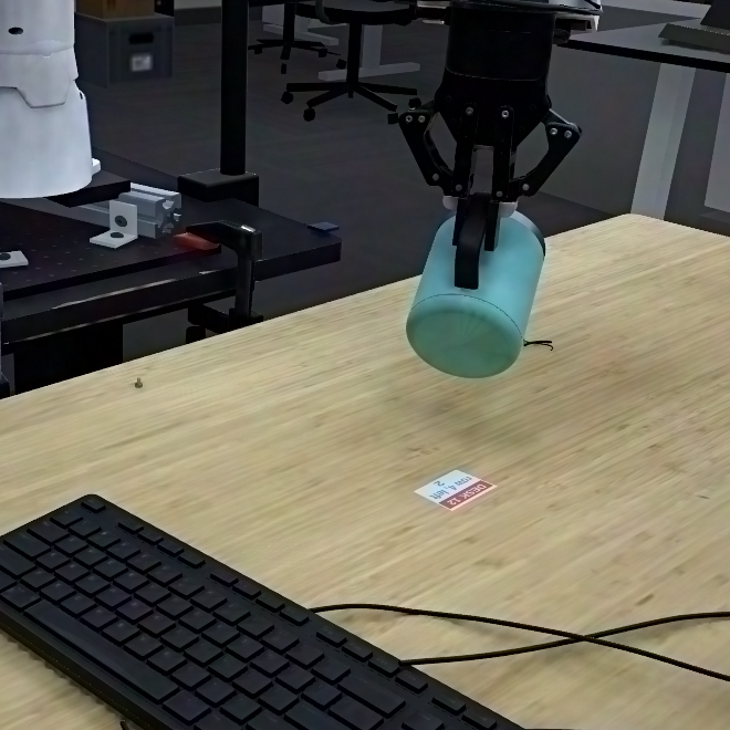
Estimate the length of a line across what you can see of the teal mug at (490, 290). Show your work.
Physical size ≈ 8.8 cm
Edge pixels: (424, 268), (532, 304)
Apparent size = √((532 − 424)² + (304 − 268)²) = 114 px
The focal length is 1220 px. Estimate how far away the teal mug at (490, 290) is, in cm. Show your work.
Distance from the camera = focal length × physical size / apparent size = 1220 × 8.8 / 114 = 94.2 cm
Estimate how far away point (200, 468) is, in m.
0.921
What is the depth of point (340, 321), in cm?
121.4
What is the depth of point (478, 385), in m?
1.074
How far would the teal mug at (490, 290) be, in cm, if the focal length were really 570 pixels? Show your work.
Distance from the camera = focal length × physical size / apparent size = 570 × 8.8 / 114 = 44.0 cm
